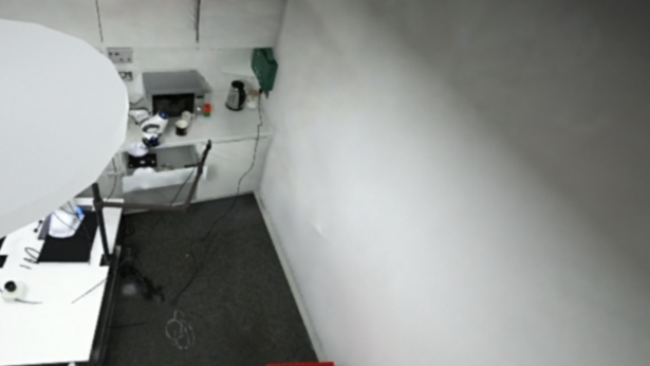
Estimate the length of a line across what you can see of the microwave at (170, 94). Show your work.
Actual size ≈ 44.8 cm
Opposite edges: (143, 95), (204, 93)
Size in the image = √((204 - 143)² + (95 - 93)²) = 61 px
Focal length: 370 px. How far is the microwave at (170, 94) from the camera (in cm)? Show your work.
Depth = focal length × actual size / size in the image = 370 × 44.8 / 61 = 271.7 cm
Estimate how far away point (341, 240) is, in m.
2.295
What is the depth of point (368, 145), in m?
1.931
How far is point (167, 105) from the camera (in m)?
2.863
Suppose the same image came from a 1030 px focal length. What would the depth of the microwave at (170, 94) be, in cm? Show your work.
Depth = focal length × actual size / size in the image = 1030 × 44.8 / 61 = 756.5 cm
